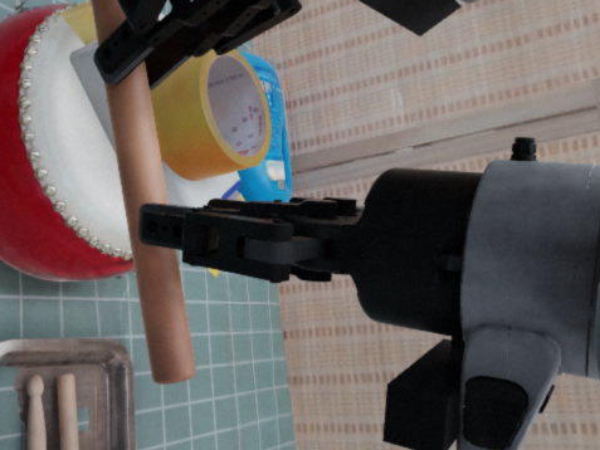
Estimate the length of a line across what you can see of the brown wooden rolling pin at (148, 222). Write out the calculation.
Actual span ≈ 17.9 cm
Edges: (124, 78), (175, 383)
Apparent span = √((175 - 124)² + (383 - 78)²) = 309 px
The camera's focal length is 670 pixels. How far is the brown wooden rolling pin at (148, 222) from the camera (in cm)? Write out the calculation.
Depth = focal length × actual span / apparent span = 670 × 17.9 / 309 = 38.8 cm
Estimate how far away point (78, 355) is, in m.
0.627
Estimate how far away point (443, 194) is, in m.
0.286
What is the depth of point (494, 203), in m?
0.266
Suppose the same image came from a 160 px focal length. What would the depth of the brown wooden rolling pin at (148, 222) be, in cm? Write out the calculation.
Depth = focal length × actual span / apparent span = 160 × 17.9 / 309 = 9.3 cm
